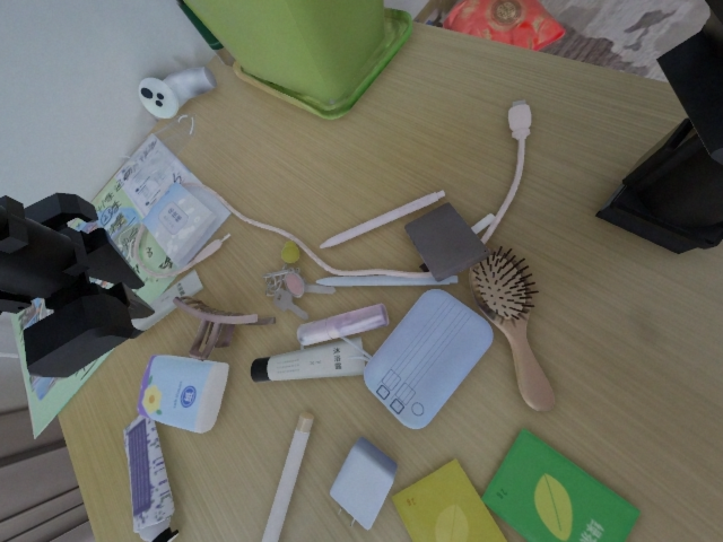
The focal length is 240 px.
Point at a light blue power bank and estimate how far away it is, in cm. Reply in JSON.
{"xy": [420, 391], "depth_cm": 19.5}
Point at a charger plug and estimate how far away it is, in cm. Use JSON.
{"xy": [368, 475], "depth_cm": 19.2}
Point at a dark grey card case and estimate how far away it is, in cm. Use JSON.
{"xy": [452, 236], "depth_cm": 22.7}
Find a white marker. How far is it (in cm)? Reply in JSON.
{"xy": [272, 533], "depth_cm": 21.2}
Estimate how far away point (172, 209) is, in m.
0.356
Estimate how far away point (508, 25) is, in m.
1.065
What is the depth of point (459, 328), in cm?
19.9
